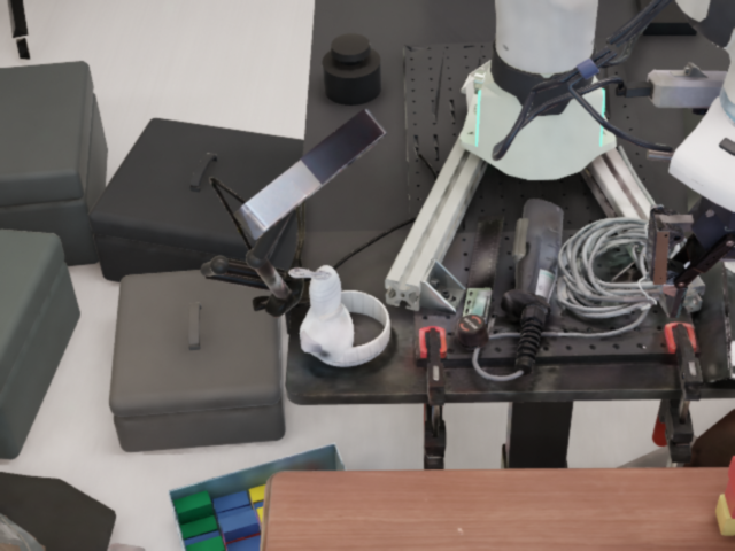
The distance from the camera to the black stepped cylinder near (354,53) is 5 feet.
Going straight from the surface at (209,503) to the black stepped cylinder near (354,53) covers 3 feet.
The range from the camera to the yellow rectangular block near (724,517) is 4 feet.
